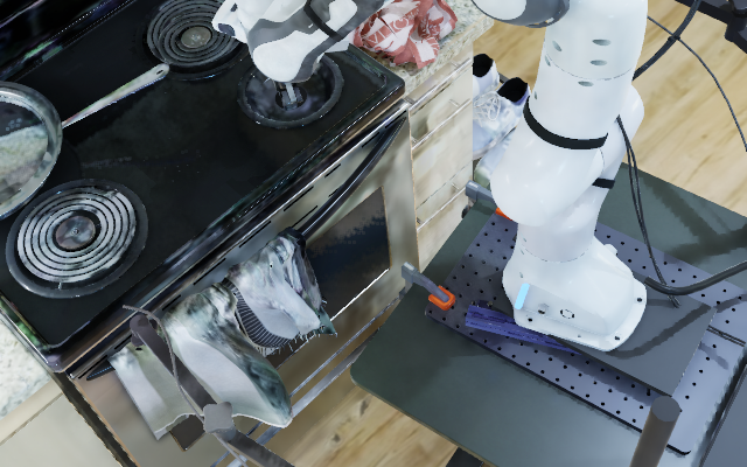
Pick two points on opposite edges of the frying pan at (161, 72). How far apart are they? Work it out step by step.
Real span ≈ 19.0 cm
Opposite edges: (70, 117), (169, 67)
Span in pixels = √((169 - 70)² + (117 - 67)²) = 111 px
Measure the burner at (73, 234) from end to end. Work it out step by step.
Real span ≈ 18.9 cm
Opposite edges: (22, 261), (131, 206)
Span in pixels = √((131 - 22)² + (261 - 206)²) = 122 px
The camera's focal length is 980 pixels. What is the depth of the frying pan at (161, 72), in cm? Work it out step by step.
Depth = focal length × real span / span in pixels = 980 × 19.0 / 111 = 167.7 cm
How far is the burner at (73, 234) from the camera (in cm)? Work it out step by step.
Depth = focal length × real span / span in pixels = 980 × 18.9 / 122 = 151.8 cm
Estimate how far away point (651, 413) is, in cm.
105.1
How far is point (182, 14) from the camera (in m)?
1.816
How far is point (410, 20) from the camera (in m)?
1.790
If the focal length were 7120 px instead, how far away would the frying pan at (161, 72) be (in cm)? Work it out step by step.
Depth = focal length × real span / span in pixels = 7120 × 19.0 / 111 = 1218.7 cm
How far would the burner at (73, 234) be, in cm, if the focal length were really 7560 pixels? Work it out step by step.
Depth = focal length × real span / span in pixels = 7560 × 18.9 / 122 = 1171.2 cm
